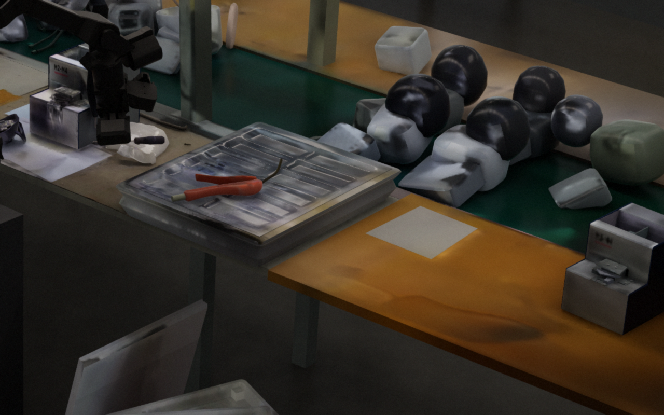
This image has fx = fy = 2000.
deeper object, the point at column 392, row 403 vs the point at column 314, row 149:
the point at column 392, row 403
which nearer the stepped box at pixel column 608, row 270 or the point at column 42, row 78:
the stepped box at pixel column 608, row 270
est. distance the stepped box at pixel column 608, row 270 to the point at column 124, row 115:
0.96 metres
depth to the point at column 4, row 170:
3.83 metres
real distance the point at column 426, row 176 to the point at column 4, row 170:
0.81 metres
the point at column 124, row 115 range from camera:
3.70 metres
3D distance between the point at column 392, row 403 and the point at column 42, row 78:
1.11 metres
